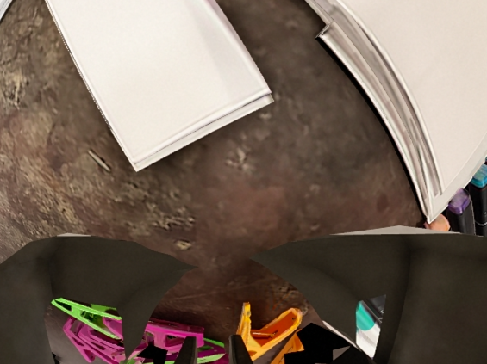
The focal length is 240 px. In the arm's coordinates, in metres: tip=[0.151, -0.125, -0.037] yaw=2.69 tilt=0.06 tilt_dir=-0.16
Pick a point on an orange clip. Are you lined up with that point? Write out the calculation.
Orange clip: pixel (251, 337)
Spot straight below the gripper: (215, 308)
Gap right in the image ≈ 0.021 m
Gap up in the image ≈ -0.020 m
Image right, in the arm's axes = (cos(yaw), sin(yaw)) = (cos(2.69), sin(2.69)) = (-0.900, 0.436)
Image up, in the arm's axes = (-sin(yaw), cos(yaw)) = (-0.436, -0.900)
Move = gap right * image right + gap up * image up = 0.021 * (-0.900, 0.436) + (-0.020) * (-0.436, -0.900) = (-0.010, 0.027) m
New position = tip + move = (0.151, -0.125) + (-0.010, 0.027) = (0.141, -0.098) m
Distance to move = sqrt((-0.010)^2 + 0.027^2) = 0.029 m
Lined up (within 0.02 m)? 0.029 >= 0.02, so no
